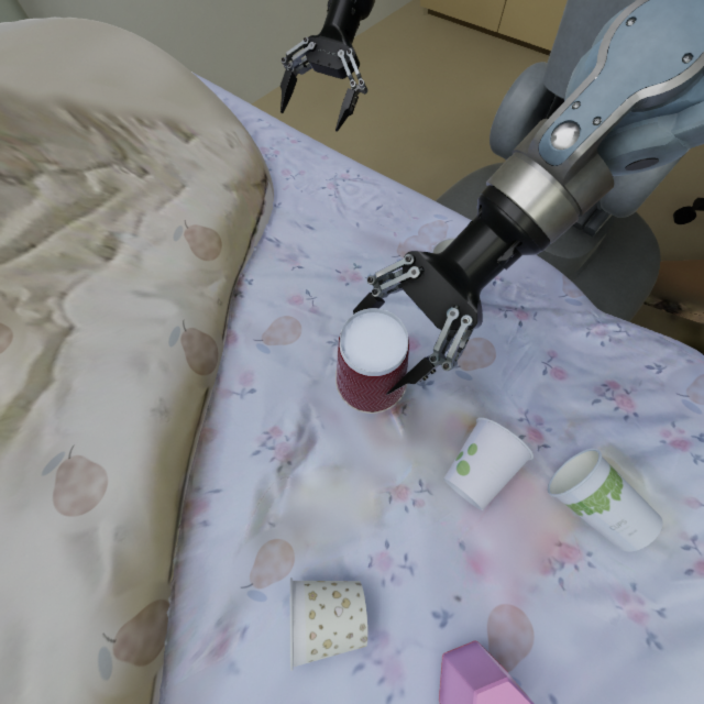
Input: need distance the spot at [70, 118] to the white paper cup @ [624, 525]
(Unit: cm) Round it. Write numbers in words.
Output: Eighty-nine centimetres.
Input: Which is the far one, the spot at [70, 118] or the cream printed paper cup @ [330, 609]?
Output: The spot at [70, 118].
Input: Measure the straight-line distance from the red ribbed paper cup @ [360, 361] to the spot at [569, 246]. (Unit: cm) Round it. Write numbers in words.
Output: Sixty-six centimetres.
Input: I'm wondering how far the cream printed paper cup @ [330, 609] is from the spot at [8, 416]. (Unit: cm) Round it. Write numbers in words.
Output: Forty centimetres.
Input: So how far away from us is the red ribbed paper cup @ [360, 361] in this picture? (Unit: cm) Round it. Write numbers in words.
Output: Thirty-three centimetres.
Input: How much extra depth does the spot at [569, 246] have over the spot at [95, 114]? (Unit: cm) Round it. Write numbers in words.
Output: Twenty centimetres.
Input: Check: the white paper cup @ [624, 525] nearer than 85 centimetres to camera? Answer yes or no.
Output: Yes.
